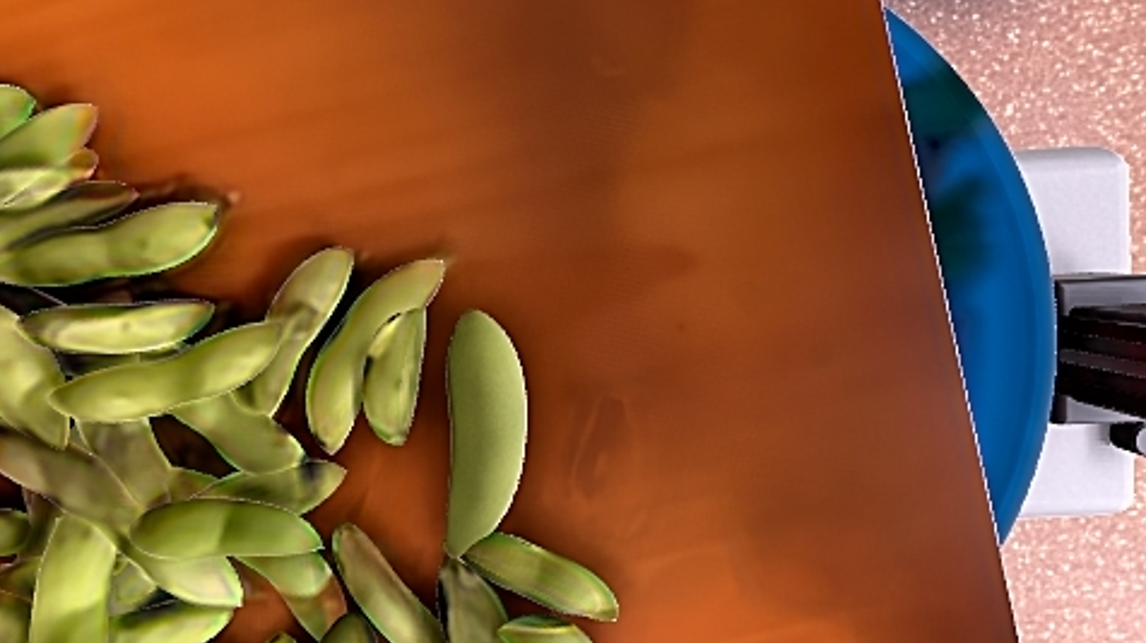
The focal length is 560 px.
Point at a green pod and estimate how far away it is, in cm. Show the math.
Pixel: (492, 413)
Endpoints: (486, 313), (486, 536)
Apparent size = 536 - 313 = 223 px
Real size ~ 4.4 cm
Depth = focal length * real size / apparent size = 560 * 4.4 / 223 = 11.0 cm
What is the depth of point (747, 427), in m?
0.116
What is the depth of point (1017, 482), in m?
0.271
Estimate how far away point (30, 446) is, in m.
0.106
